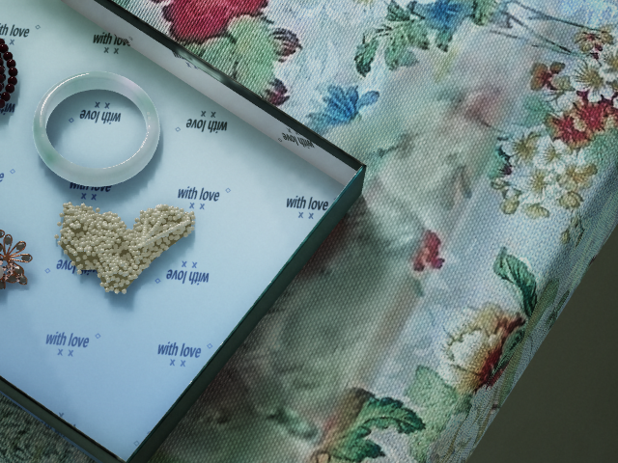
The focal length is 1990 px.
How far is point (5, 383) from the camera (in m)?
1.03
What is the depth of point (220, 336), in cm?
107.5
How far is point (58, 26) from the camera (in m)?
1.16
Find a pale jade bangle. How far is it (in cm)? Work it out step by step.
Position in the image: (102, 174)
Edges: (32, 129), (160, 129)
Size in the image = 160 - 32 = 128 px
Real size ~ 7.1 cm
Distance from the camera = focal length * real size / size in the image = 1990 * 7.1 / 128 = 110.4 cm
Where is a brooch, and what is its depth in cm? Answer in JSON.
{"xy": [11, 262], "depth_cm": 108.5}
